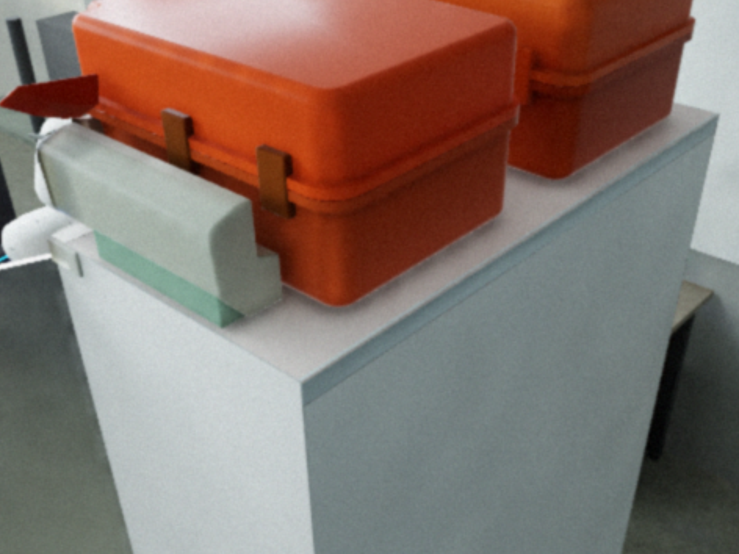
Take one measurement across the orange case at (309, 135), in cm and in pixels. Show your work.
True size ≈ 53.2 cm
Endpoints: (72, 77), (505, 183)
Size in pixels = √((505 − 72)² + (183 − 77)²) = 446 px
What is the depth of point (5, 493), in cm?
132.6
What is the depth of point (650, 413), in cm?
175.2
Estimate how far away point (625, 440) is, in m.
1.700
